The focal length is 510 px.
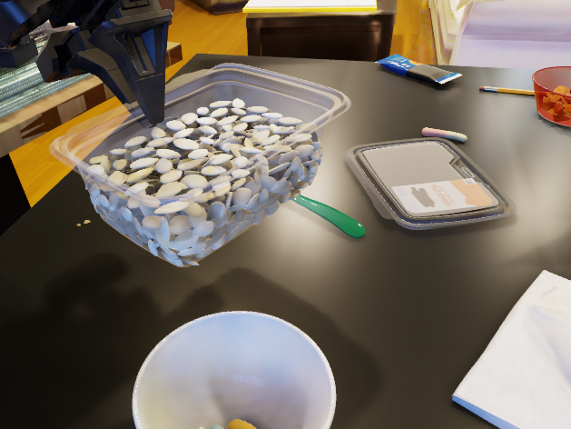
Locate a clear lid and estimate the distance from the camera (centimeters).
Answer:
(437,181), 56.4 centimeters

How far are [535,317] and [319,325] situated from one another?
6.34 inches

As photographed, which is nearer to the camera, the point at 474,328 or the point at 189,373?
the point at 189,373

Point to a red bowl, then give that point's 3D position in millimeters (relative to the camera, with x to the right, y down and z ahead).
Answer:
(561, 114), at (349, -127, 685)

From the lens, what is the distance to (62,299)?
42.1 centimetres

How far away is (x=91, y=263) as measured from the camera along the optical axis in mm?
461

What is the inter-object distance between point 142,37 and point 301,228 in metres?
0.235

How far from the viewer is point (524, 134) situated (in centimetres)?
68.0

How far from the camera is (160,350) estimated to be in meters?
0.301

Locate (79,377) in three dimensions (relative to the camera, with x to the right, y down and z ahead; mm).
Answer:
(-150, 119, 357)

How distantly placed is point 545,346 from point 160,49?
0.352m

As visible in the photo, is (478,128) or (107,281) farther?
(478,128)

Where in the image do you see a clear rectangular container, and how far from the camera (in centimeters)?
(290,92), 39.5 centimeters

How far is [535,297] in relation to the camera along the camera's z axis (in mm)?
422

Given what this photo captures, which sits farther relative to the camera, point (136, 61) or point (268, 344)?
point (136, 61)

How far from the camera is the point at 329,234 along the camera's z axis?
19.82 inches

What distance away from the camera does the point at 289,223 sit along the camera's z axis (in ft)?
1.697

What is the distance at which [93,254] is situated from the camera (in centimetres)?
47.1

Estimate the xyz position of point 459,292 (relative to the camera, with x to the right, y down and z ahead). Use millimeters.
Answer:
(144, 65, 440)

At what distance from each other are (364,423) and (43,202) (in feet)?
1.341
